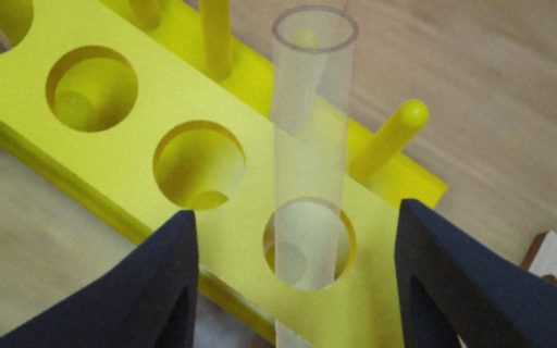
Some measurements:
camera range to the clear test tube at pixel (309, 135) = 12 cm.
the spot at pixel (101, 260) depth = 23 cm.
the spot at pixel (384, 29) → the clear test tube at pixel (309, 135) length = 15 cm.
